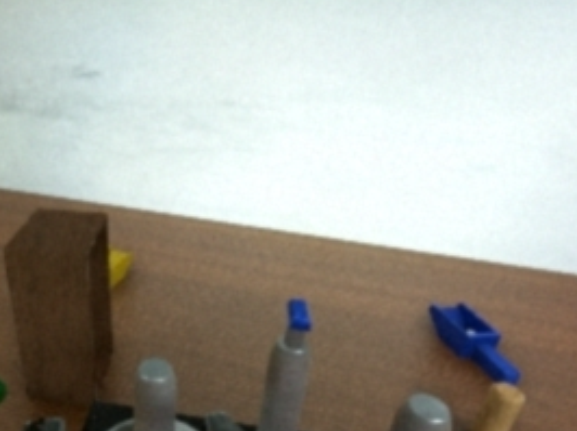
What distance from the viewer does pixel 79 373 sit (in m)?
0.27

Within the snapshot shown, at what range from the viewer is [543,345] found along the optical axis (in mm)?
463

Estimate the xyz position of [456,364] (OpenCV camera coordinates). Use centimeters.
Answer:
(11.5, 12.1, 41.5)

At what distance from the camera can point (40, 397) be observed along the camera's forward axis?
0.28 meters

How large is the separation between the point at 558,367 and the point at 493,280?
12.9 cm

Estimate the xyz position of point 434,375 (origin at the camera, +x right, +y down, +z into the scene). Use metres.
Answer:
(0.096, 0.126, 0.397)

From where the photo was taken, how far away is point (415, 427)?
4.84 inches

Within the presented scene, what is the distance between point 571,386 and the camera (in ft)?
1.37

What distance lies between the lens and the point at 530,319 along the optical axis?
49.8cm

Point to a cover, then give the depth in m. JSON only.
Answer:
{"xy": [59, 358], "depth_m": 0.265}

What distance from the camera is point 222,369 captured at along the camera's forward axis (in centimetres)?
35.1

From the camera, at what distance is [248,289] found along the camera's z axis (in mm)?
461

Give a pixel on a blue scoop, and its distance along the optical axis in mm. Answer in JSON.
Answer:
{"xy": [443, 321], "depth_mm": 438}
